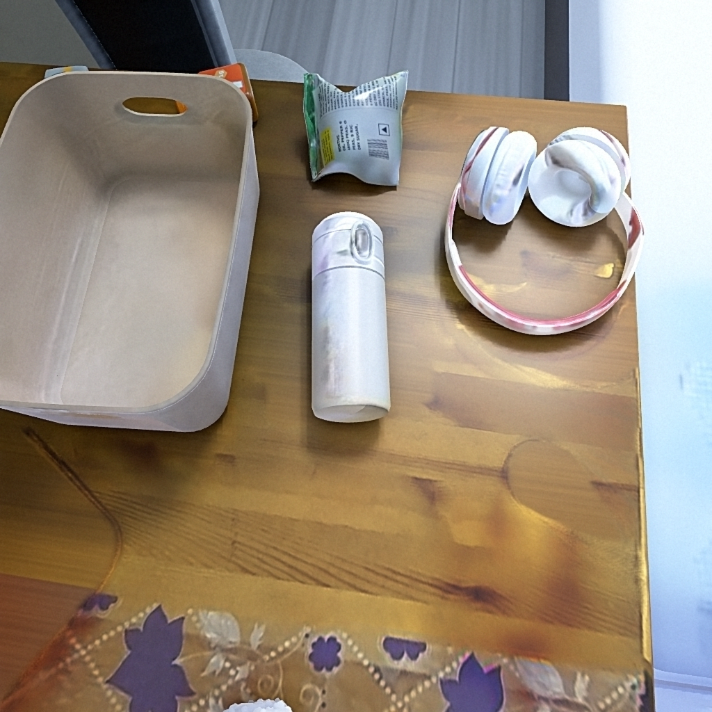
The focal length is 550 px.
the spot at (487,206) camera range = 50.6 cm
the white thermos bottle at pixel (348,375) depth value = 43.2 cm
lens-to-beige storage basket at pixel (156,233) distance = 55.5 cm
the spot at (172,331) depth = 51.9 cm
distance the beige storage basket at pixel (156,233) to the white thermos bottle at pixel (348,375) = 27.2 cm
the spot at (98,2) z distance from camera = 75.3 cm
